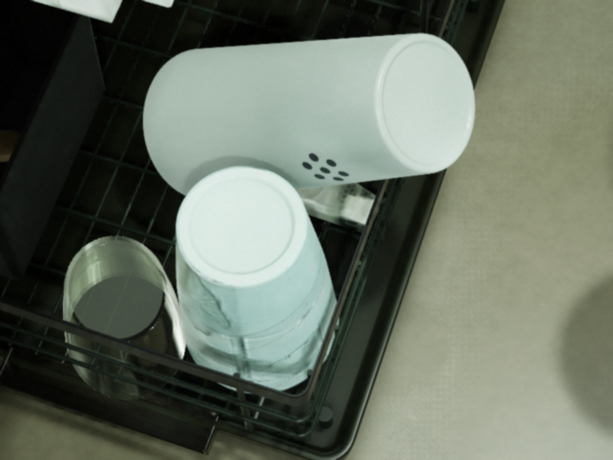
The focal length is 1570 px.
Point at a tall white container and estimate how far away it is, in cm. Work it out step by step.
Location: (337, 96)
Endpoints: (303, 41), (314, 187)
Apparent span = sqrt((314 - 303)^2 + (187 - 41)^2) = 146 px
Actual span: about 7.6 cm
Depth = focal length * actual span / apparent span = 1570 * 7.6 / 146 = 81.7 cm
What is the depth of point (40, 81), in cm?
96.8
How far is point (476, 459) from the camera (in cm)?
89.0
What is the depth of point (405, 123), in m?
0.765
